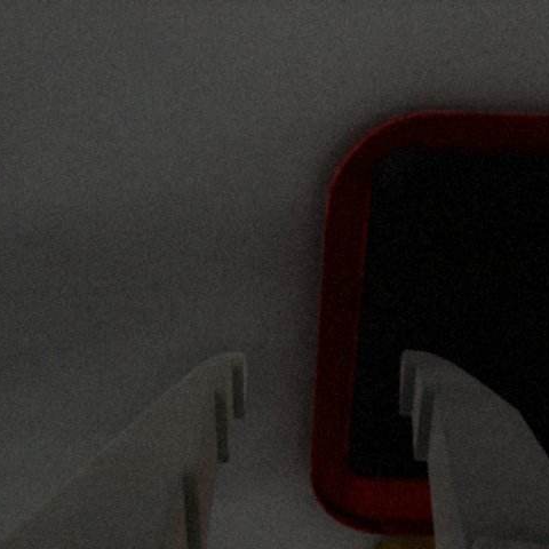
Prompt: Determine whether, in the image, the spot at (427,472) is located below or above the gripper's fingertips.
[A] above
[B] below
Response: B

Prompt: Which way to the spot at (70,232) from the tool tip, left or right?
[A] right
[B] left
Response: B

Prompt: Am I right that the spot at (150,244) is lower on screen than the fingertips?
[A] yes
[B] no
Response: B

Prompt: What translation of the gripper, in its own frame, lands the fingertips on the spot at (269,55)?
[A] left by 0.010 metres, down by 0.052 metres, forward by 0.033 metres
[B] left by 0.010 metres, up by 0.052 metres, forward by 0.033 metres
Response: B

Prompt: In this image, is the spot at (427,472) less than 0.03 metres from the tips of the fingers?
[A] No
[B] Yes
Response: A

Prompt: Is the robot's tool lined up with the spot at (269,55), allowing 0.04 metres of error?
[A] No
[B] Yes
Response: A

